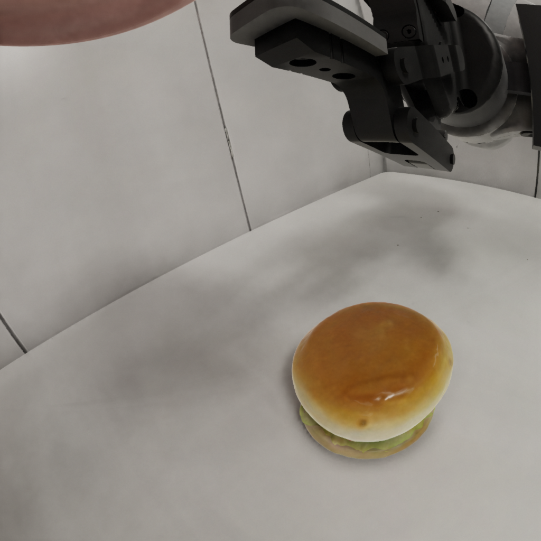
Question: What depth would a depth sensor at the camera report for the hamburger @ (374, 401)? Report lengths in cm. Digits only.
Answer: 9.7

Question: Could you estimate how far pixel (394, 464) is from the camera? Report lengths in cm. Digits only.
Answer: 11.4

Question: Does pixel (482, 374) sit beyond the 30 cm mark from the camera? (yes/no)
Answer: No.

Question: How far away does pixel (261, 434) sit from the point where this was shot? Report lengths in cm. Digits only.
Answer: 15.0

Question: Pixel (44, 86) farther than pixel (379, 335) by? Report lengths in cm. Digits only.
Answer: 7.0

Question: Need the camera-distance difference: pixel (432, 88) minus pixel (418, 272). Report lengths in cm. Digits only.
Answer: -17.9

